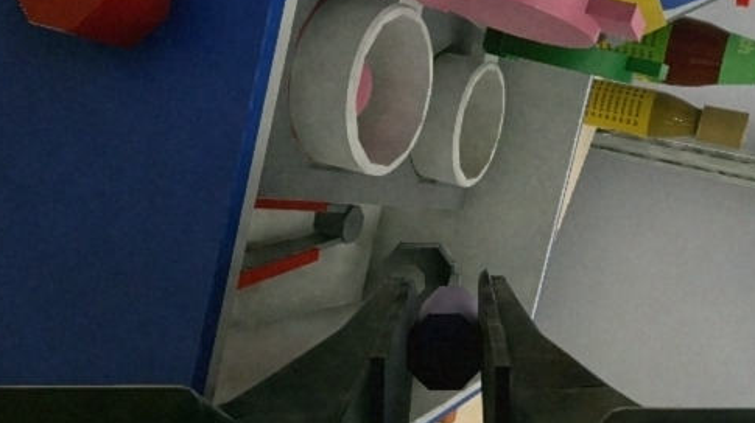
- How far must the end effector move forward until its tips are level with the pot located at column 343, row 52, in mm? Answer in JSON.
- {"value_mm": 63}
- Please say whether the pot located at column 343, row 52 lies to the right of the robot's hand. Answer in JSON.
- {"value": false}
